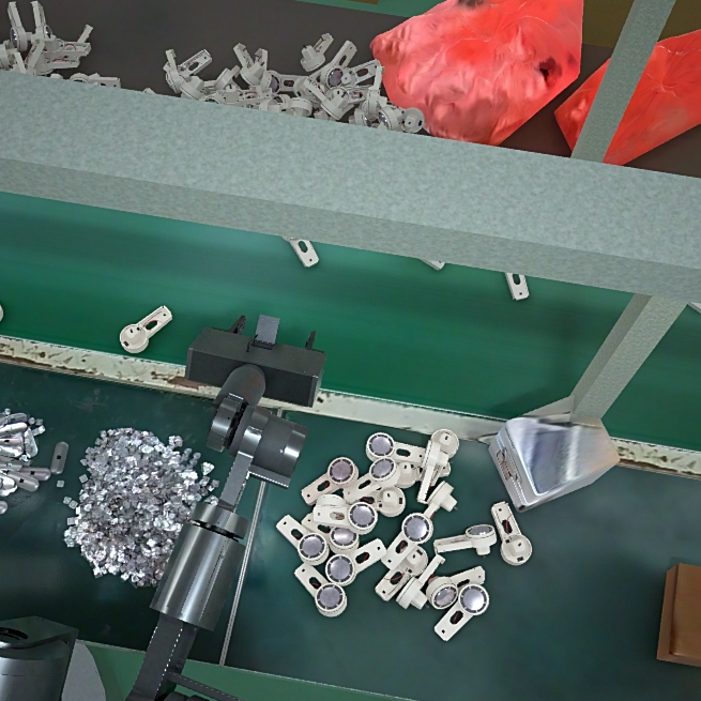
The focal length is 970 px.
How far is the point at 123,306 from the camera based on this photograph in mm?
1616

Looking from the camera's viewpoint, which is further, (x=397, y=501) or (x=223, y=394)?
(x=397, y=501)

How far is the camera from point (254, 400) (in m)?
1.124

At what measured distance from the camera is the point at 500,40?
1.814 m

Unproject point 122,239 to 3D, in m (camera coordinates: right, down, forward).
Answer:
(-0.393, -0.192, 1.672)

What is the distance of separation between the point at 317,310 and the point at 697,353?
63.6 centimetres

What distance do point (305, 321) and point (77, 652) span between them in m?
0.722

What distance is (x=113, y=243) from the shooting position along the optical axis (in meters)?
1.667

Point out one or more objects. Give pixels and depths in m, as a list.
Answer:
- white housing (138, 340): 1.571 m
- grey metal case (537, 451): 1.367 m

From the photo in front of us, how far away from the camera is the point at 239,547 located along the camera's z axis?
1.021 metres

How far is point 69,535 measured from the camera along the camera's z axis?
1.448 m

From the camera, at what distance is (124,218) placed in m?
1.689

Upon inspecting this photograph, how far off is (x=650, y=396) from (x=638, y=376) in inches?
1.52

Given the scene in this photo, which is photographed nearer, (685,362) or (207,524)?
(207,524)

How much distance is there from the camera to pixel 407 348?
1.607 metres

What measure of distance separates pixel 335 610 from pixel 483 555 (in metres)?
0.239

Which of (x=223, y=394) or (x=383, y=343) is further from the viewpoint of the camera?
(x=383, y=343)

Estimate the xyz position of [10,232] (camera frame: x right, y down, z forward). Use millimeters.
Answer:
(-586, -203, 1667)
